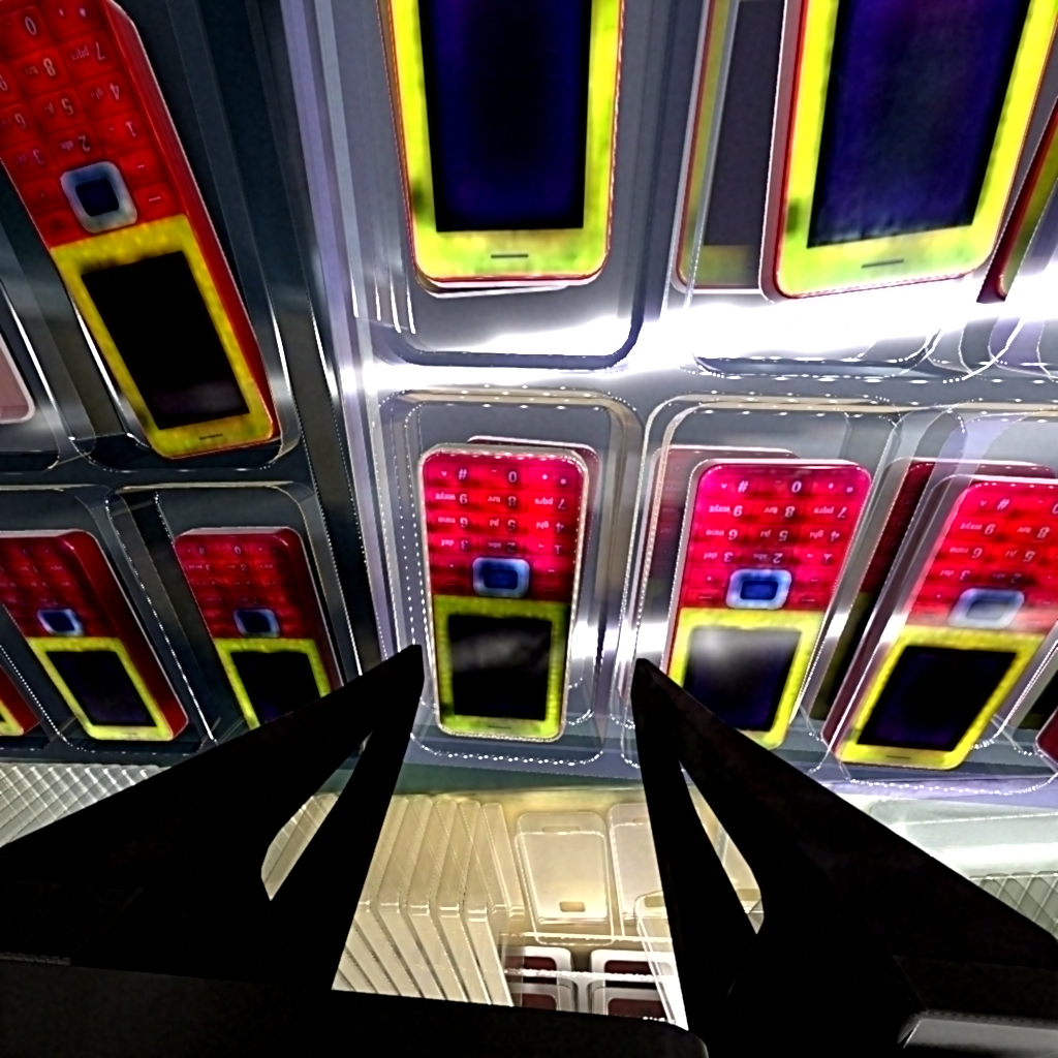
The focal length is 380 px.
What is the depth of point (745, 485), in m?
0.120
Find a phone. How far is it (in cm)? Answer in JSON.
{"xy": [78, 639], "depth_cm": 18.6}
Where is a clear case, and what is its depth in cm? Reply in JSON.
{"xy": [497, 880], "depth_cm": 25.6}
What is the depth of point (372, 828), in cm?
8.4
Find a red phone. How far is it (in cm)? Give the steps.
Location: (507, 540)
Endpoints: (431, 591), (572, 596)
Apparent span = √((572 − 431)² + (596 − 591)²) = 141 px
Actual span ≈ 5.1 cm
Depth = focal length × actual span / apparent span = 380 × 5.1 / 141 = 13.7 cm
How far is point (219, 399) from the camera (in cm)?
13.8
